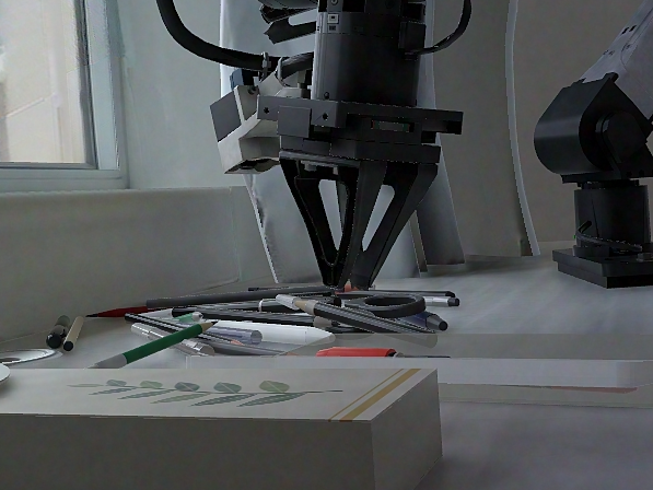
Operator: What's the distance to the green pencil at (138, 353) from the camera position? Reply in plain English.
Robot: The green pencil at (138, 353) sits about 521 millimetres away.
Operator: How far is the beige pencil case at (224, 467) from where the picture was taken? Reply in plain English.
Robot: Looks like 259 millimetres.
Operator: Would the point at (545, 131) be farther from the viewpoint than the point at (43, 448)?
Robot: yep
